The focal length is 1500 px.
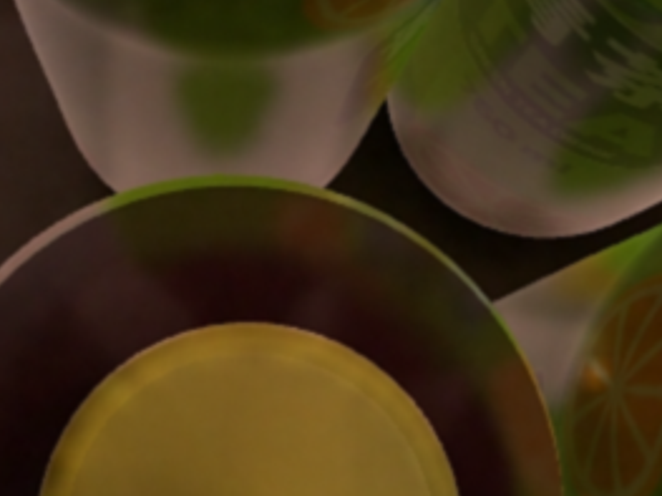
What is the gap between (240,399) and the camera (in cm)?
10.6

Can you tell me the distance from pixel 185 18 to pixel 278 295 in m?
0.052

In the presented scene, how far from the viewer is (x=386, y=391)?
0.352ft

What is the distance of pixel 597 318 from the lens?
0.591ft

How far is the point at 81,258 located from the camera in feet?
0.462

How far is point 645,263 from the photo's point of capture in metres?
0.177

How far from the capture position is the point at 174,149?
0.249 metres

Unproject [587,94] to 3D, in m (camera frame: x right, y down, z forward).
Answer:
(0.038, -0.023, 0.231)

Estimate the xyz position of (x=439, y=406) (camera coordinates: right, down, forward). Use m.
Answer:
(0.009, 0.014, 0.130)

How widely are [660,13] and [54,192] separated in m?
0.197

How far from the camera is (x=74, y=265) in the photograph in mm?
140

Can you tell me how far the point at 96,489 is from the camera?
0.104 metres

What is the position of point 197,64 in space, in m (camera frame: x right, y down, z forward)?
(-0.017, -0.023, 0.188)

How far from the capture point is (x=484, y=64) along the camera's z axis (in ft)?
0.841
